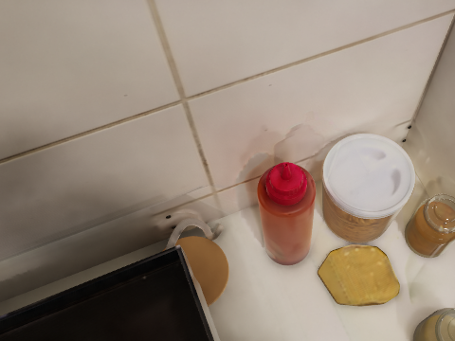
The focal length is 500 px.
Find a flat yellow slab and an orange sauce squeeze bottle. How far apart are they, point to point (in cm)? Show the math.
Flat yellow slab: pixel (348, 272), depth ≈ 84.5 cm
Orange sauce squeeze bottle: pixel (281, 242), depth ≈ 74.9 cm
Offset in the image plane ≈ 12.9 cm
Depth offset = 84.5 - 74.9 = 9.6 cm
Straight-line distance = sqrt(offset in the image plane^2 + depth offset^2) = sqrt(12.9^2 + 9.6^2) = 16.1 cm
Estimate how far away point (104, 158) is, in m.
0.60
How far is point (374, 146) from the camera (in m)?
0.78
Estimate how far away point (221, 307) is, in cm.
82.5
